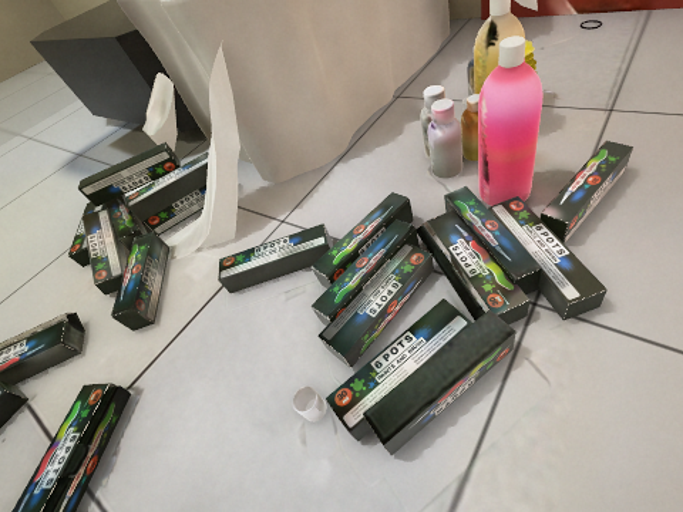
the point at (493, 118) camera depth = 39 cm.
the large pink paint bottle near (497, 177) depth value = 44 cm.
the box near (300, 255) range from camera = 50 cm.
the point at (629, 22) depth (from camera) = 70 cm.
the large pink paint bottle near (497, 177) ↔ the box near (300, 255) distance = 28 cm.
